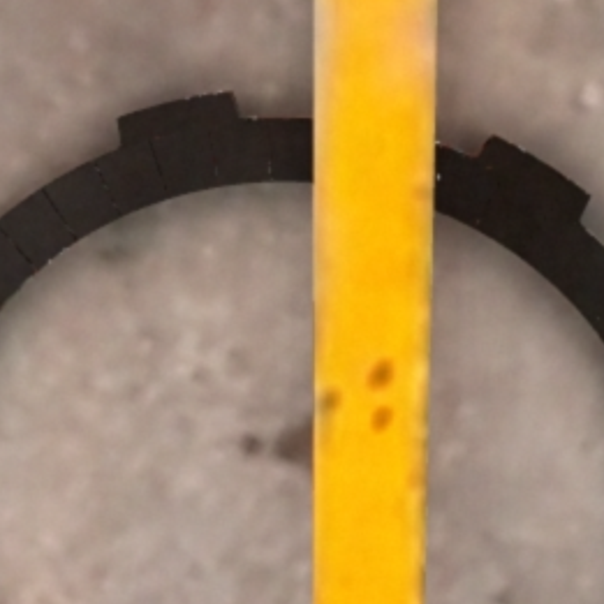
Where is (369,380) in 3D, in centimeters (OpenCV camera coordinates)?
(0.7, 0.8, 10.1)

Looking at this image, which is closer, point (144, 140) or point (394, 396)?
point (394, 396)

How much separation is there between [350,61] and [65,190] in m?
0.051

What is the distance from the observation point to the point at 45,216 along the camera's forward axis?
13.2 centimetres

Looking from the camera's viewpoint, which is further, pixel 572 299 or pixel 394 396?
pixel 572 299

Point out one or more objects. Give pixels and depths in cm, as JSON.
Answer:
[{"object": "flat yellow strip", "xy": [385, 329], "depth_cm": 10.0}]

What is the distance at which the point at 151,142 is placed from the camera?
129 millimetres

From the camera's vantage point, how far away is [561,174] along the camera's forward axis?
0.410ft

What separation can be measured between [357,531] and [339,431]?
0.034 ft

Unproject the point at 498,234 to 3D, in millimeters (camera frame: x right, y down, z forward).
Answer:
(25, -8, 127)

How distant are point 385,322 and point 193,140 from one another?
1.64 inches

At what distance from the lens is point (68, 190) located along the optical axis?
131 mm

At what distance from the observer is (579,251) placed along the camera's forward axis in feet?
0.416

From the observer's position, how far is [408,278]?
0.324 ft

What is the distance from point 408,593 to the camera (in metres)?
0.106

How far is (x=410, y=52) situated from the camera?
0.308ft
